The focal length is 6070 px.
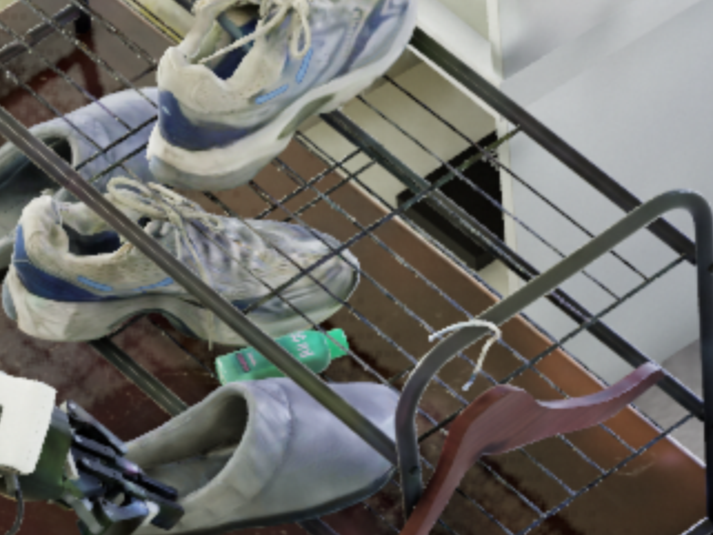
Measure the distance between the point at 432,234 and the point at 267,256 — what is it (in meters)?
1.248

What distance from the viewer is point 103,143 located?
15.460 feet

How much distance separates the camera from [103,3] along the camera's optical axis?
5.147 meters

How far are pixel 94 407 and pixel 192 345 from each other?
0.324 feet

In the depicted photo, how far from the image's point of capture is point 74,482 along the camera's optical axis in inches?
171.18

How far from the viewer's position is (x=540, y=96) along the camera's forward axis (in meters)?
5.511

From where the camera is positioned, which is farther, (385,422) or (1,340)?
(1,340)

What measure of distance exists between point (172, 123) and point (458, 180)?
1.436 m

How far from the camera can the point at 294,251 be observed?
466.0 centimetres

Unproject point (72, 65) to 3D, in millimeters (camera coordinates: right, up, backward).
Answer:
(-239, 170, -5099)

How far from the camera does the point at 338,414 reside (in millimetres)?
4377

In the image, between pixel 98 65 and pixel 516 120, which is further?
pixel 98 65

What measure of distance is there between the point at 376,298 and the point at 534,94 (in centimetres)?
65.6

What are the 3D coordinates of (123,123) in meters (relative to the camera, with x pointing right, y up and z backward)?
(-0.177, 0.110, -4.604)

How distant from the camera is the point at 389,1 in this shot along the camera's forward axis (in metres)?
4.603

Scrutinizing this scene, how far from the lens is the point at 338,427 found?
14.686 feet

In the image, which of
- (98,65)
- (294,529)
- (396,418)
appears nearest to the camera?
(396,418)
